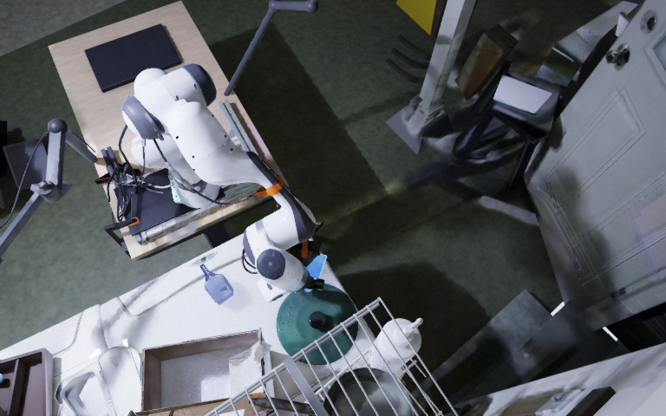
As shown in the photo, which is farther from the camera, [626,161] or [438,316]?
[438,316]

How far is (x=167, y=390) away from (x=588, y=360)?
1.934 metres

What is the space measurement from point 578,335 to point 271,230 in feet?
6.070

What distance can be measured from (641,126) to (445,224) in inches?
42.18

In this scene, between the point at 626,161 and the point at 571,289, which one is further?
the point at 571,289

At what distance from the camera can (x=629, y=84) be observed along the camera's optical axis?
73.31 inches

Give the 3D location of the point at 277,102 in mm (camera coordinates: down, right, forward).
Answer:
(-658, -344, 2970)

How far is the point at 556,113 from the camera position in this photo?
8.803 ft

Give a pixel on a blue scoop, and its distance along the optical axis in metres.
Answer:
(214, 288), 1.459 metres

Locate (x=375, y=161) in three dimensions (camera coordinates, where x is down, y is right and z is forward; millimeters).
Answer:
(-274, 253, 2804)

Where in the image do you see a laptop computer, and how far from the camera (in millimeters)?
[134,49], 2009 millimeters

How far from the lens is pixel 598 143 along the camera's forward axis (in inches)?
81.55

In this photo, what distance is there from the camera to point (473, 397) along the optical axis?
2.146 m

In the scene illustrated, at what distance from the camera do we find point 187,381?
124.4cm

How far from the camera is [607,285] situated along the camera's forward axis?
2.083m

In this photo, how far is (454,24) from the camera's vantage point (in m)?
2.153

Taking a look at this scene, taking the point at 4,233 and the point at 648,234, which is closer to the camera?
the point at 4,233

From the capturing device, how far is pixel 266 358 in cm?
124.9

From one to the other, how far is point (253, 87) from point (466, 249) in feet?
5.382
